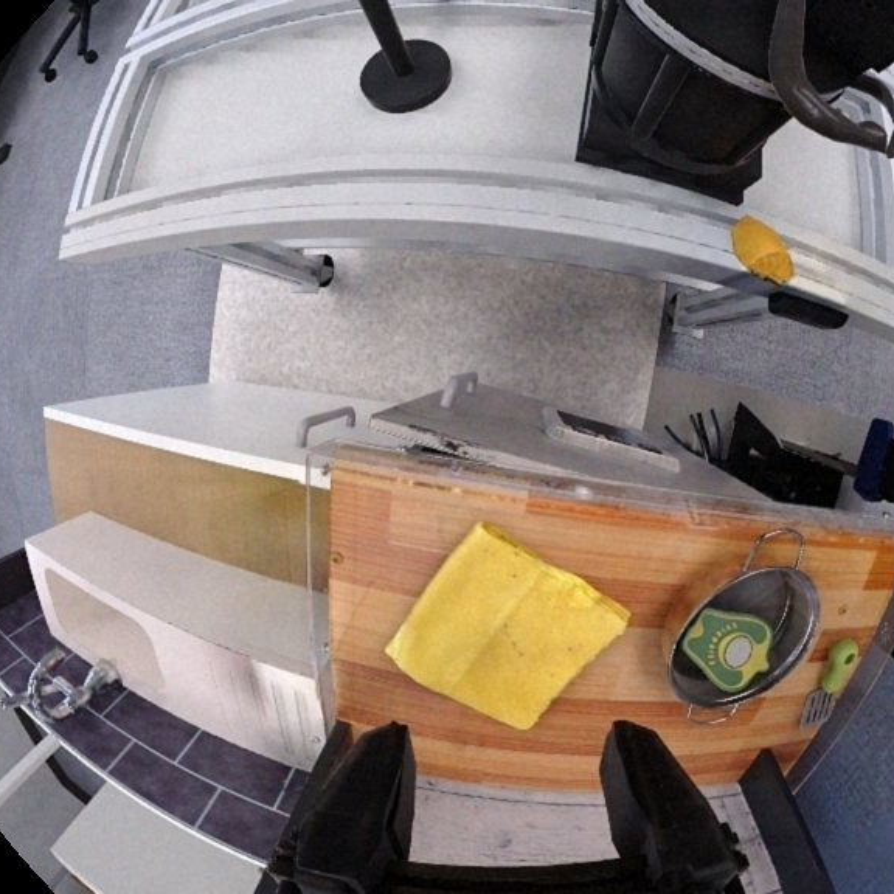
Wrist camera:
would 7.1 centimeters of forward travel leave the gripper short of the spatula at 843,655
yes
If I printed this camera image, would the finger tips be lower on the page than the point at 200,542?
yes
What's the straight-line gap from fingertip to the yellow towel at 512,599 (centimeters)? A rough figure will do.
13 centimeters
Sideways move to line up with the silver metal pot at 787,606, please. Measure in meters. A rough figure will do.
right 0.18 meters
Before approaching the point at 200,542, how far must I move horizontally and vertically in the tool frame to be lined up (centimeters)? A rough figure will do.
left 28 centimeters and down 5 centimeters
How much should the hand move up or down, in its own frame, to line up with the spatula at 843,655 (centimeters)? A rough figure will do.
down 9 centimeters
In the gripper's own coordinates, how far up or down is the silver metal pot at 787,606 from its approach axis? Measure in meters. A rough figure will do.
down 0.04 meters
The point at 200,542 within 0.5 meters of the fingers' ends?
yes
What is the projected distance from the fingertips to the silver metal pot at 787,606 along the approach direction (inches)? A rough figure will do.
5 inches
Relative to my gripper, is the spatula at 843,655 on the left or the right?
right
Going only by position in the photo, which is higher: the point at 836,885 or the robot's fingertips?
the robot's fingertips
